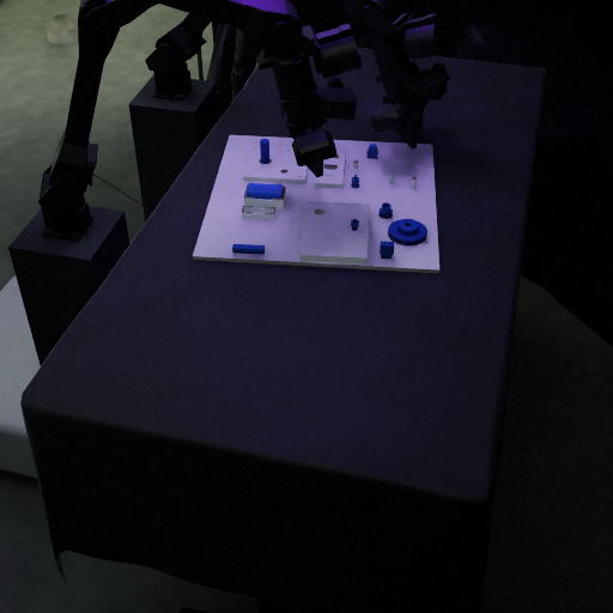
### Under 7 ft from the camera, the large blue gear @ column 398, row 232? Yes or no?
Yes

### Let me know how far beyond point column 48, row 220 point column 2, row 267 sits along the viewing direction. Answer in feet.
About 3.8 ft

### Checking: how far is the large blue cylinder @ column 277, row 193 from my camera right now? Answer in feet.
About 4.7 ft

